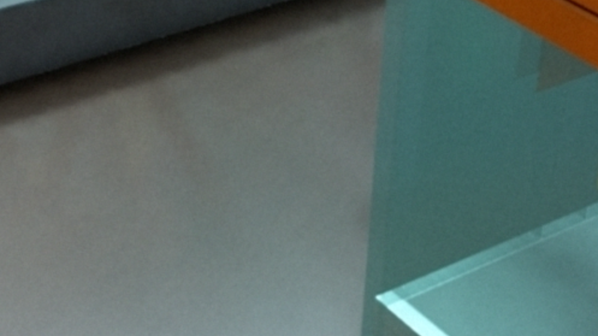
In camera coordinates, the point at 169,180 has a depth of 18.3 centimetres.
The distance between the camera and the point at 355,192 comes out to 18.2 centimetres.
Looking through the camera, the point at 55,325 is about 15.5 centimetres away.
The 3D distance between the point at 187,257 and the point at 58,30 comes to 5.4 centimetres.
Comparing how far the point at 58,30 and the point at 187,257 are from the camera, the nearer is the point at 187,257.
